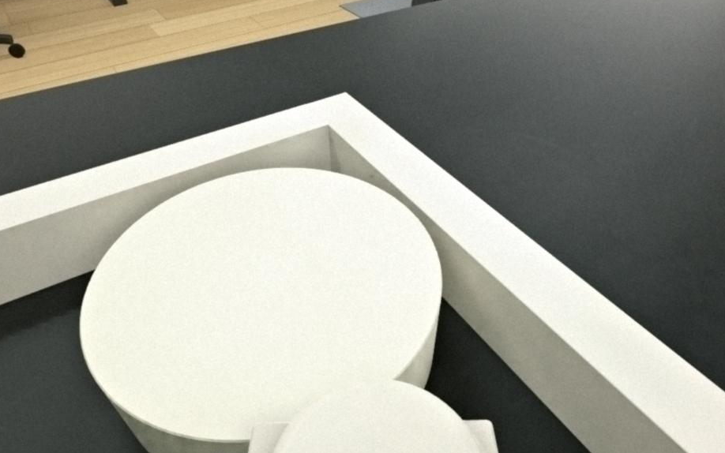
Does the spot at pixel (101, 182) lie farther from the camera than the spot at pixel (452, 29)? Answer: no
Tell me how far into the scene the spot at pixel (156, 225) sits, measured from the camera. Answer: 15.6 cm
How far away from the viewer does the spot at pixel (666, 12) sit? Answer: 36.6 cm
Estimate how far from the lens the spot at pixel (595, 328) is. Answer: 12.6 cm
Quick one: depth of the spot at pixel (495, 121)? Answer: 25.7 cm
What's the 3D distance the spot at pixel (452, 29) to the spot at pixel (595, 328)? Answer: 27.6 cm
